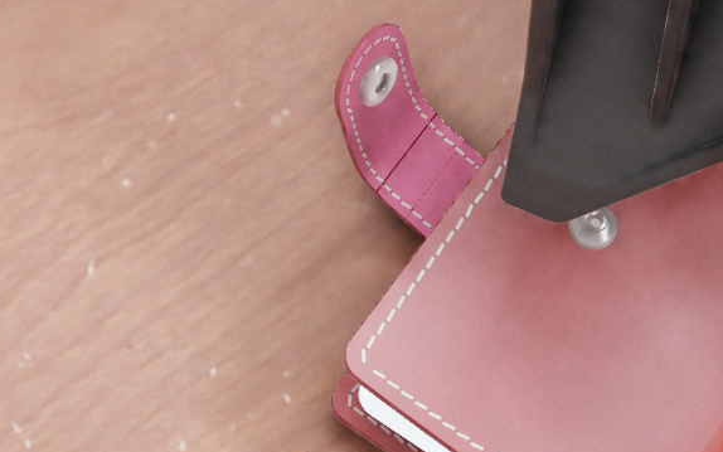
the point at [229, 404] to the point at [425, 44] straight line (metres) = 0.090
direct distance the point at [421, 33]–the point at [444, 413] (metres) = 0.104
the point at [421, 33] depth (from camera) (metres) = 0.586
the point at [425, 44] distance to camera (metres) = 0.585
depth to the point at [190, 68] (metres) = 0.587
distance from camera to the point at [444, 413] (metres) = 0.515
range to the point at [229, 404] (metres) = 0.554
